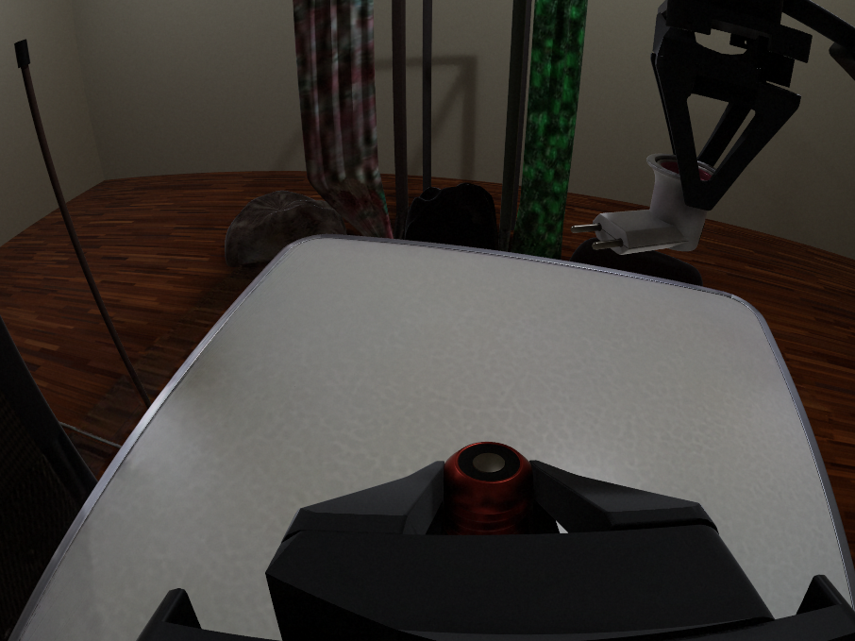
[request] The white plug adapter — depth? In m, please. Tell me briefly.
[reply] 0.250 m, roughly.
[request] Up or down, going by the wrist camera, to point the end effector at the white plug adapter? Answer in a sentence.
[reply] Nudge it up.
[request] Should the hand be moved left or right to match up with the white plug adapter? Tell me briefly.
[reply] Going by the photo, right.
